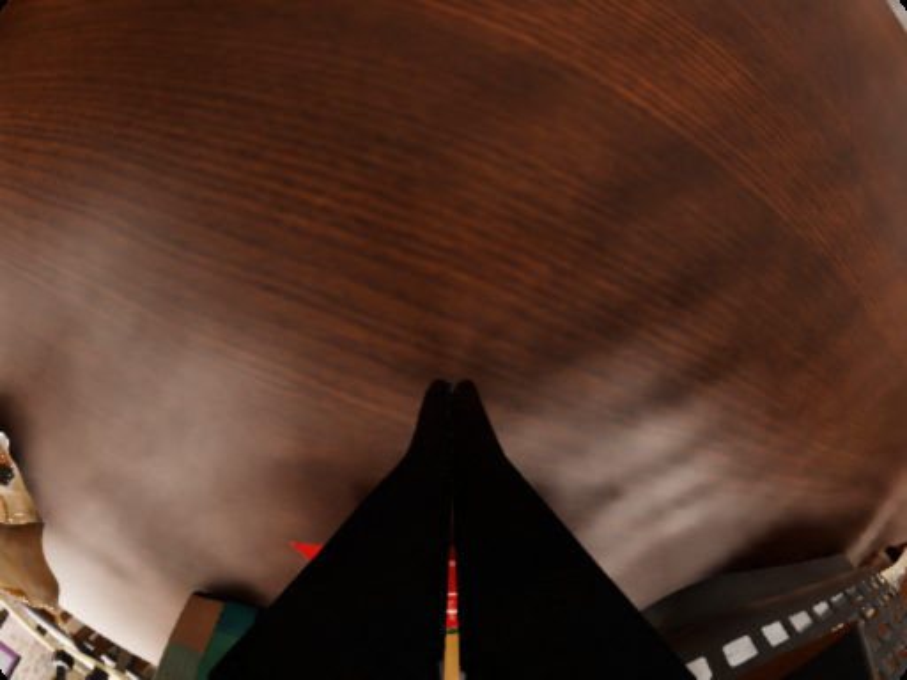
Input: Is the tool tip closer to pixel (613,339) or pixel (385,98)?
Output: pixel (613,339)
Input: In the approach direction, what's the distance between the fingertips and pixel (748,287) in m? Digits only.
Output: 0.02
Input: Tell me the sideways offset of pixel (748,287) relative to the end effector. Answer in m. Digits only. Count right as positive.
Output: 0.09
